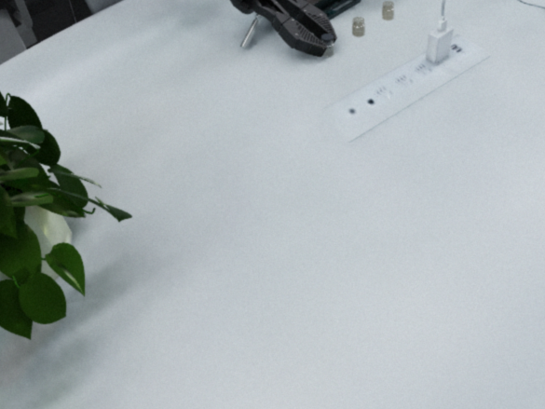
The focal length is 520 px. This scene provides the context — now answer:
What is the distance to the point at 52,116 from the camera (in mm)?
785

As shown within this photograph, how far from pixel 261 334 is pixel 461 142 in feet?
1.18

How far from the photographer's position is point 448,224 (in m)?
0.57

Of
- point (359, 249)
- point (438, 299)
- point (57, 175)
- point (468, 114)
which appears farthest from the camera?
point (468, 114)

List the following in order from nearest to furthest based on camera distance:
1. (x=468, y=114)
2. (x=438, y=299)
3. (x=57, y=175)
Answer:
(x=438, y=299), (x=57, y=175), (x=468, y=114)

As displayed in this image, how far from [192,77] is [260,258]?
1.179 ft

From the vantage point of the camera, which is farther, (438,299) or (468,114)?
(468,114)

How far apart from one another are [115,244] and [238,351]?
0.21 meters

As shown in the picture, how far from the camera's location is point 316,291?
1.769 ft

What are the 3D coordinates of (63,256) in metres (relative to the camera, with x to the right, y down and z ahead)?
(-0.199, 0.050, 0.462)

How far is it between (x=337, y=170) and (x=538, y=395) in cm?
35.4

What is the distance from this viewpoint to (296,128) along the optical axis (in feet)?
2.27

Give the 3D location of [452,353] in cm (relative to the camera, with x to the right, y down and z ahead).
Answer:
(17.7, 14.8, 47.4)

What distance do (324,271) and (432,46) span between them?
1.295 feet

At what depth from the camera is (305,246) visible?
1.888 ft

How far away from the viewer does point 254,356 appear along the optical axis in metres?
0.50

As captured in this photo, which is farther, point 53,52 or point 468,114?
point 53,52

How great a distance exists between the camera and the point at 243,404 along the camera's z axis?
47.3cm

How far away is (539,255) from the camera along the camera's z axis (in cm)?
52.4

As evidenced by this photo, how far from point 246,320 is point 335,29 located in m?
0.53

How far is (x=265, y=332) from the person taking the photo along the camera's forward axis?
518mm

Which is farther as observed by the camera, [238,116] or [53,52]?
[53,52]

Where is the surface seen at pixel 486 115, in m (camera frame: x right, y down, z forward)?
(0.297, -0.122, 0.664)
